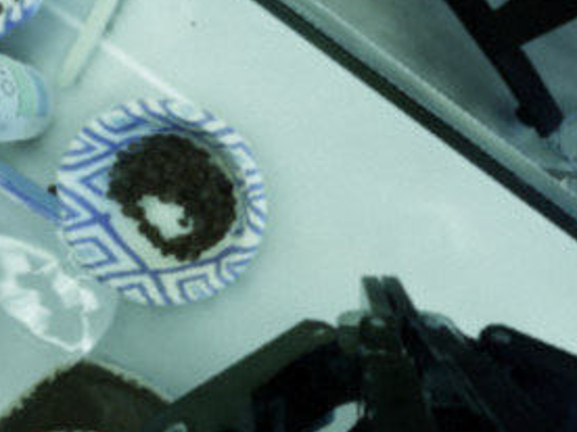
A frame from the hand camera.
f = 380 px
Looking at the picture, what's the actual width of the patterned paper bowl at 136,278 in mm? 149 mm
